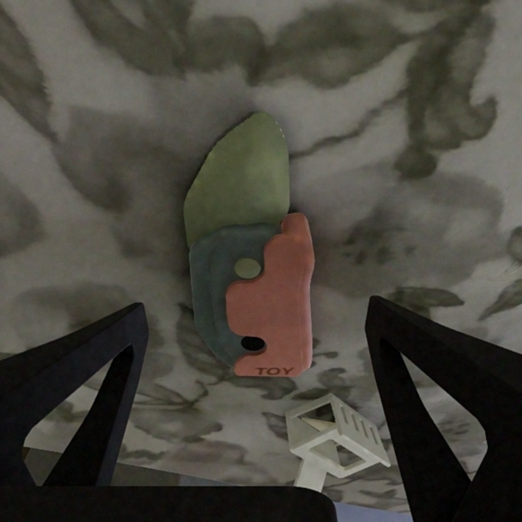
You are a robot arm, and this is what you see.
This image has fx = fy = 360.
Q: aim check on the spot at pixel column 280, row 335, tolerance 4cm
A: Yes.
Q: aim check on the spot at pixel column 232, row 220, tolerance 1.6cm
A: No.
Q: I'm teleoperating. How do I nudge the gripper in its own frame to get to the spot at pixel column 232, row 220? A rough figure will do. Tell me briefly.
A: Go 1cm left, 3cm up and 1cm forward.
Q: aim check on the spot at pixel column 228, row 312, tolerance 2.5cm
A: Yes.
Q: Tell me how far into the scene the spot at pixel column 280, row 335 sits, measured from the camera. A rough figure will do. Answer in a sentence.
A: In this image, the depth of the spot at pixel column 280, row 335 is roughly 14cm.
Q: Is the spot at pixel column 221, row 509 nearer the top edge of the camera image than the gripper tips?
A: No.
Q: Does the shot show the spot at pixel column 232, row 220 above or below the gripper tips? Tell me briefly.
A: The spot at pixel column 232, row 220 appears above the gripper tips in the shot.
